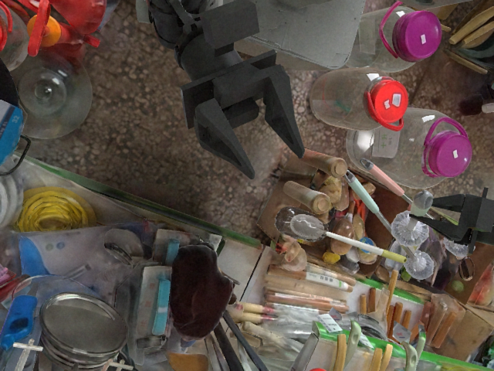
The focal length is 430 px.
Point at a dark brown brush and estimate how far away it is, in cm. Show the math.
Location: (195, 263)
Endpoints: (198, 242), (205, 337)
Apparent size = √((205 - 198)² + (337 - 242)²) = 95 px
Real size ≈ 21.7 cm
Distance from the camera = focal length · real size / apparent size = 430 · 21.7 / 95 = 98.2 cm
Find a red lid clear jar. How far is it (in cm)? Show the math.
Location: (336, 101)
Endpoints: (340, 127), (357, 68)
Apparent size = √((357 - 340)² + (127 - 68)²) = 61 px
Real size ≈ 17.2 cm
Distance from the camera = focal length · real size / apparent size = 430 · 17.2 / 61 = 121.2 cm
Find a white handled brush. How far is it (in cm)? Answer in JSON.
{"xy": [289, 219], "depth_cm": 106.6}
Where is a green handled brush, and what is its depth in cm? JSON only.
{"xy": [413, 235], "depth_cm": 104.3}
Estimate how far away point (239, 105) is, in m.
0.453
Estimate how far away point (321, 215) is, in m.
1.133
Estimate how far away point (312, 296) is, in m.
1.292
